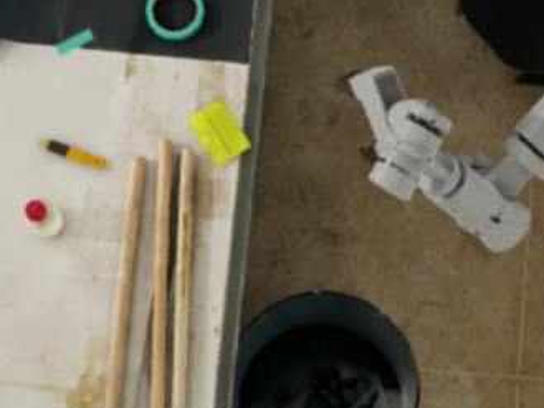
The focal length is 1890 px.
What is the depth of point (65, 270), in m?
3.099
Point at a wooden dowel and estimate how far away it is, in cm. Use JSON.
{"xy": [156, 339], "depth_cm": 304.9}
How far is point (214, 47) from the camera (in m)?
3.154
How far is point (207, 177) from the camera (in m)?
3.116
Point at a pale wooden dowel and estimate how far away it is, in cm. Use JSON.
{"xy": [184, 190], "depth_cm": 309.1}
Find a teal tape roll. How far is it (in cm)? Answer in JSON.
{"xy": [199, 9], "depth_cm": 314.7}
